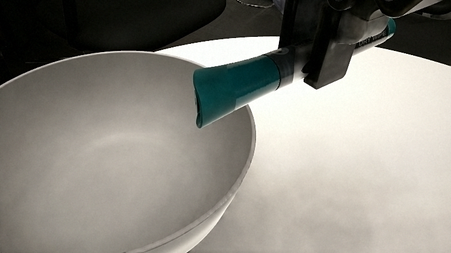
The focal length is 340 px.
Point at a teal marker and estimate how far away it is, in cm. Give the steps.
Pixel: (287, 63)
Edge pixels: (288, 45), (300, 79)
Apparent size = √((300 − 288)² + (79 − 45)²) = 36 px
True size ≈ 1.6 cm
Distance = focal length × true size ÷ apparent size = 340 × 1.6 ÷ 36 = 15.1 cm
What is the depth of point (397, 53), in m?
0.418
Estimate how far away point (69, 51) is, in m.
1.815
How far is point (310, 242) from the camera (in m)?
0.220
